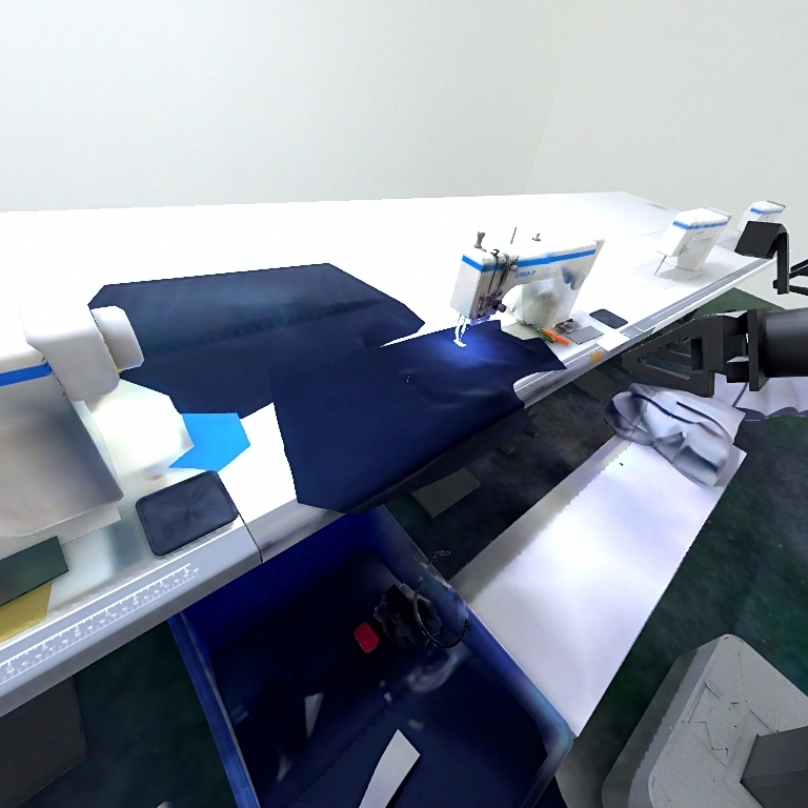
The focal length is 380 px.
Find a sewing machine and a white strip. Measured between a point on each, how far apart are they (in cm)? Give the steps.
Sewing machine: at (559, 280), depth ≈ 98.0 cm
White strip: at (387, 771), depth ≈ 56.2 cm
Gap in the image plane ≈ 94.9 cm
Depth gap = 98.0 - 56.2 = 41.8 cm
Straight-line distance = sqrt(gap in the image plane^2 + depth gap^2) = sqrt(94.9^2 + 41.8^2) = 103.7 cm
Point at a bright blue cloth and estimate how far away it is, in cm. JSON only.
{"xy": [227, 443], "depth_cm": 59.3}
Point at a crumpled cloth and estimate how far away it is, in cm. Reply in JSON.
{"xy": [655, 419], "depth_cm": 124.4}
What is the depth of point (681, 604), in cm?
128.7
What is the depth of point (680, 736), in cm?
79.3
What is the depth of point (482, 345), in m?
0.942
